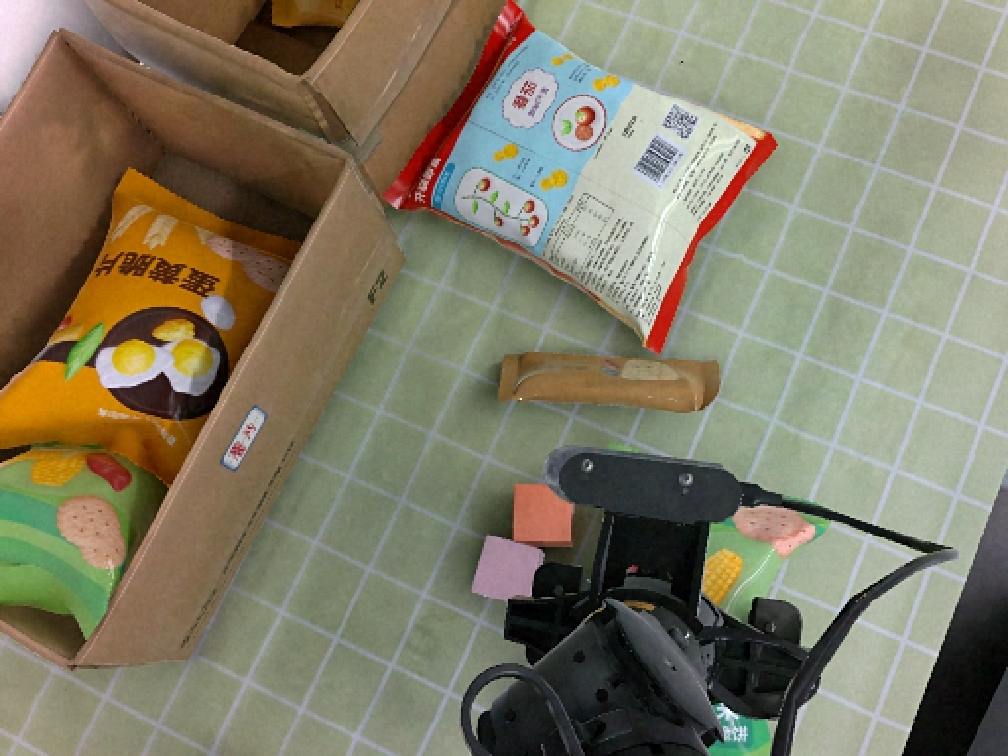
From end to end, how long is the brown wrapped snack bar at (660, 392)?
Roughly 13.8cm.

